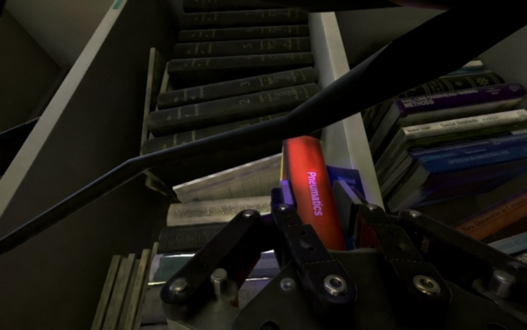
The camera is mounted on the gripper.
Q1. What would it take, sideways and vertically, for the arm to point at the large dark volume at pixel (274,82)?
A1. 0.7 inches to the left, then 3.2 inches up.

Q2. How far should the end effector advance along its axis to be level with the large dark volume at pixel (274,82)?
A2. Approximately 10.9 inches.

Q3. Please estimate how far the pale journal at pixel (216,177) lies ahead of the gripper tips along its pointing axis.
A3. Approximately 6.9 inches.

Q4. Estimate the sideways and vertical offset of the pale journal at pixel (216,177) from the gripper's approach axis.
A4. 4.2 inches to the left, then 2.3 inches down.

